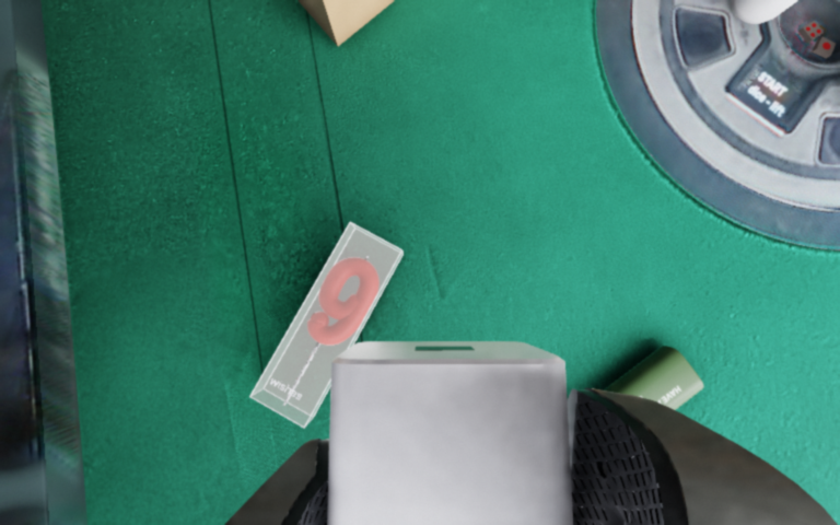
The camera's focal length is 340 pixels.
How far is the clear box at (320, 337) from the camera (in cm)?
14.7
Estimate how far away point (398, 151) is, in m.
0.172
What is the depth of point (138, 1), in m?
0.180
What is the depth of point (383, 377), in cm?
6.4
